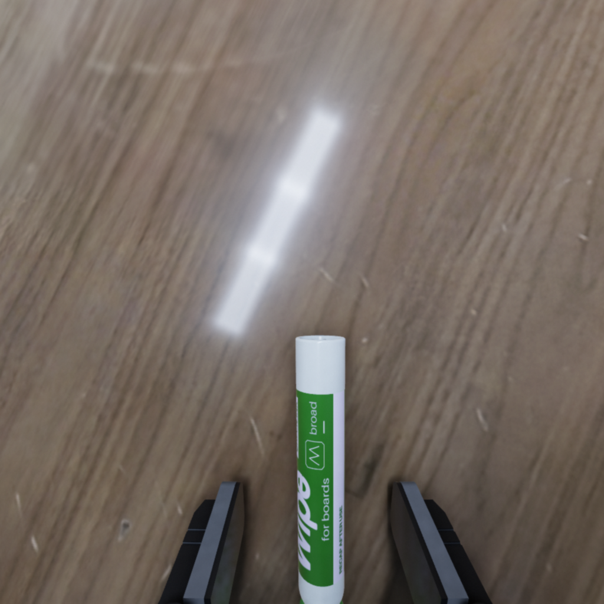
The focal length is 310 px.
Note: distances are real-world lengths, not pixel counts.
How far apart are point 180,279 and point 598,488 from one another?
0.18 m

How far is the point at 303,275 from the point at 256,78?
0.08 metres

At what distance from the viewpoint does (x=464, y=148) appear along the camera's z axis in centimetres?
12.3

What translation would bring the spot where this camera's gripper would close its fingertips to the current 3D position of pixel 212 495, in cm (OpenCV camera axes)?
(-4.1, 0.3, 1.1)

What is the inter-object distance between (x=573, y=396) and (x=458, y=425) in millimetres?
46

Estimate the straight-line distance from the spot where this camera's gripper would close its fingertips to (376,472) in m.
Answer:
0.03

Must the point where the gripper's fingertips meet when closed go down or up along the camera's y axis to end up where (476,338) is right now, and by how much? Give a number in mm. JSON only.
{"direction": "up", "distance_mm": 59}

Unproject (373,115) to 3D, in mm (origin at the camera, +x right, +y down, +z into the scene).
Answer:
(29, -75, 124)

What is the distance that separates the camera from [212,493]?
0.394 feet

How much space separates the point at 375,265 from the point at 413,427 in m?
0.07

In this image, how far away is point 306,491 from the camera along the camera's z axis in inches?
4.10

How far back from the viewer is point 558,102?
0.405 ft

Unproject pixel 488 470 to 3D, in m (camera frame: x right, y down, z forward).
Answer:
(0.073, 0.066, 0.120)

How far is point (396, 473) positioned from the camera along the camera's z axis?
0.12m

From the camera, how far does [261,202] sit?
0.403 feet

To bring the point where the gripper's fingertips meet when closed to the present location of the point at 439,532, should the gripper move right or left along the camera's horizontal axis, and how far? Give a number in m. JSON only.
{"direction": "right", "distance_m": 0.036}

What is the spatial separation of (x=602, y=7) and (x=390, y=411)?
184 mm

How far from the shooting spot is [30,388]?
12.2cm

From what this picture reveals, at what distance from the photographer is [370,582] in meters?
0.12

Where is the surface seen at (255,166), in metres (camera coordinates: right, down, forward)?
(-0.019, -0.054, 0.123)

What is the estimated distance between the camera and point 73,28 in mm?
125

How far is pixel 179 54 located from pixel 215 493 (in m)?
0.18
